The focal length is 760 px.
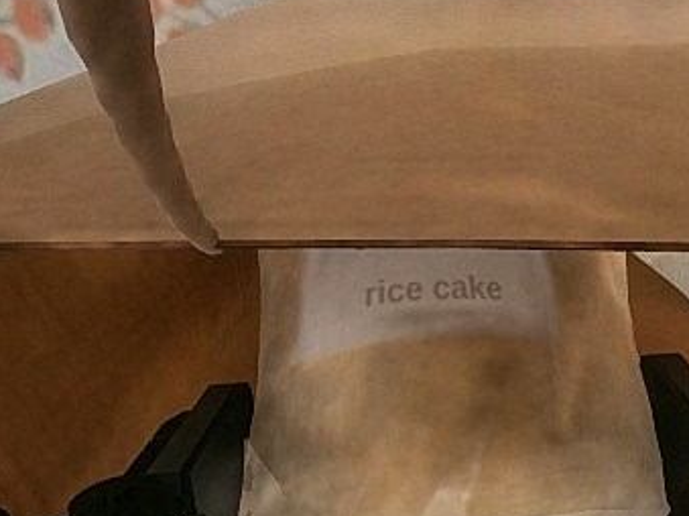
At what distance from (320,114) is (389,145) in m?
0.019

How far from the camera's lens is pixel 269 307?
0.530 feet

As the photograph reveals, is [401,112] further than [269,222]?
Yes

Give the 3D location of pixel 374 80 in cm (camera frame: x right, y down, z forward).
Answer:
(0.6, -3.1, 13.4)

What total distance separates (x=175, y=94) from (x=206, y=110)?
0.049ft

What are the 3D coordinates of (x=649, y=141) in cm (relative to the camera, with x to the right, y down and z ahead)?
(4.0, -1.5, 9.5)

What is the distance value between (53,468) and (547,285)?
0.094 m

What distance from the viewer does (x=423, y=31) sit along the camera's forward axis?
16.9 centimetres

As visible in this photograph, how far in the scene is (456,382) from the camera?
0.384 ft

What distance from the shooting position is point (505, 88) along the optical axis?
12.1 centimetres

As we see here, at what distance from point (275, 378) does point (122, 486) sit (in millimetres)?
44

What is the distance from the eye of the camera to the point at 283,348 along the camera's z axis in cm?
14.6

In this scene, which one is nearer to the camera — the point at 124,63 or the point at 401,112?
the point at 124,63

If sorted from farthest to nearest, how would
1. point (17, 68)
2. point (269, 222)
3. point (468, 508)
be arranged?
point (17, 68)
point (468, 508)
point (269, 222)

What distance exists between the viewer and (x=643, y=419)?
0.421 feet

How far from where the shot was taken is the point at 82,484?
151 millimetres

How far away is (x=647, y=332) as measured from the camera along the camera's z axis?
22.7 cm

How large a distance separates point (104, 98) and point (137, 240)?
0.059m

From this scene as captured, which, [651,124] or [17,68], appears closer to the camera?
[651,124]

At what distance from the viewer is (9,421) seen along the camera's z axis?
13.8cm

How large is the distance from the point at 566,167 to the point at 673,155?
0.013 meters

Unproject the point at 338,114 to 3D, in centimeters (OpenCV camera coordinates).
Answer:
(-0.1, -2.2, 12.1)

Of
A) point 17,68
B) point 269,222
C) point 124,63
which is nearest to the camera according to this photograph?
point 124,63
